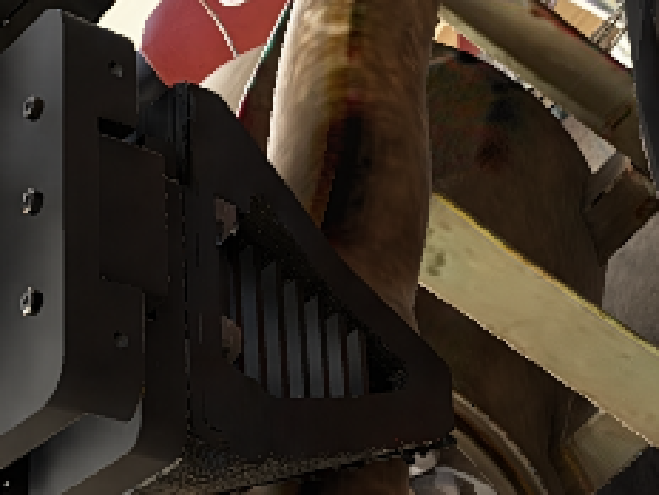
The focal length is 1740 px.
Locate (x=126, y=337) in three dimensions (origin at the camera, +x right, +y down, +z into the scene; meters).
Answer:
(-0.028, 0.012, 0.239)

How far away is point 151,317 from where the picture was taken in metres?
0.253

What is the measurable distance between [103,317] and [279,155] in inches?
4.67

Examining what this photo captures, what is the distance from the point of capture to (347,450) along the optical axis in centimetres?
28.6

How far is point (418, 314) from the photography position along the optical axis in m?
0.567

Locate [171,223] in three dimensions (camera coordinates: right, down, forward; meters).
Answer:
(-0.024, -0.004, 0.263)

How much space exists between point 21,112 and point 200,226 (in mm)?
32

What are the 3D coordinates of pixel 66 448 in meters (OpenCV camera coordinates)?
(-0.039, 0.030, 0.257)

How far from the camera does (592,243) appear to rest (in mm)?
697

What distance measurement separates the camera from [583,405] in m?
0.579

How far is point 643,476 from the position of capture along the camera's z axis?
67.8 cm

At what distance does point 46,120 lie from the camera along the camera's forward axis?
252 mm

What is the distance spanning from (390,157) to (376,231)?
0.018m

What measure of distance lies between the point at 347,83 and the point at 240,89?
0.342 metres

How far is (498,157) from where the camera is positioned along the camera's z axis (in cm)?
65.9

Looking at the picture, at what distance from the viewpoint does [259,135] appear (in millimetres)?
477

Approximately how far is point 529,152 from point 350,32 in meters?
0.323
